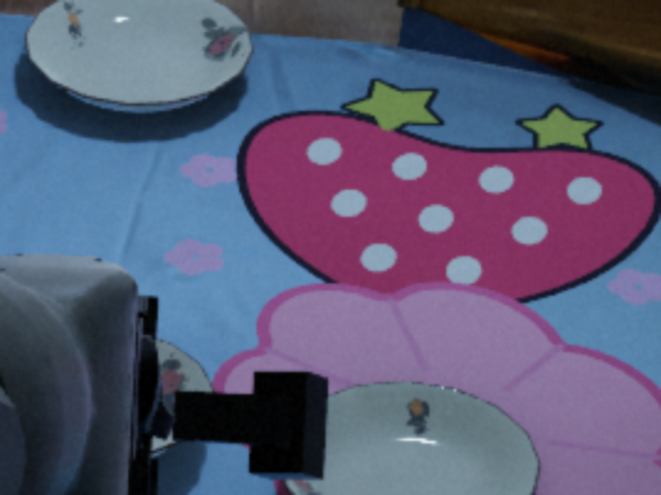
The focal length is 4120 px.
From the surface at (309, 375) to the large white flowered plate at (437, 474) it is 0.5ft.
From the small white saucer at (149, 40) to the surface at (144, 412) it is 1.9ft.
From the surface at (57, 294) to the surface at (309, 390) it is 1.0ft.
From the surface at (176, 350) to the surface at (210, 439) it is 0.6ft.
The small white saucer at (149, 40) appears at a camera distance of 6.9ft.
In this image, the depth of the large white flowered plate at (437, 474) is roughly 6.0ft.
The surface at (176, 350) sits 6.1ft from the camera.
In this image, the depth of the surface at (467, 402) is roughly 6.0ft.
